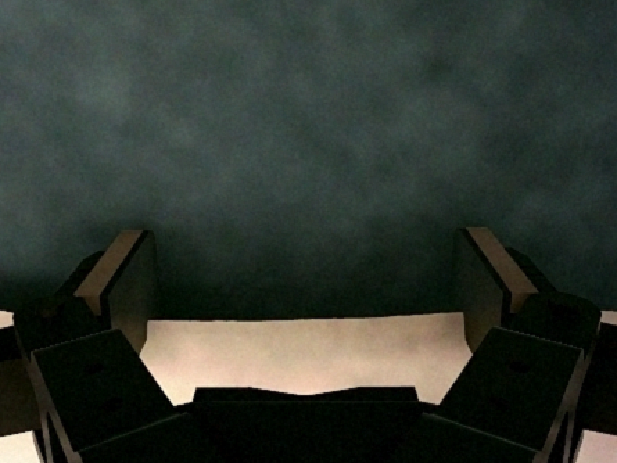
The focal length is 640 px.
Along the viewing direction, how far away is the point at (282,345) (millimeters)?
Estimated at 146mm.

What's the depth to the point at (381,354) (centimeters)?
The camera is 14.5cm from the point at (381,354).

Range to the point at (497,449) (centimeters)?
6.6cm or so.

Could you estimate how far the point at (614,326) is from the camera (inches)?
The camera is 4.5in from the point at (614,326).

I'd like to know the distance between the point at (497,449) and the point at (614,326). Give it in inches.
Estimated: 2.3in.

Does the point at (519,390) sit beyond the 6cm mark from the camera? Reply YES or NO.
YES

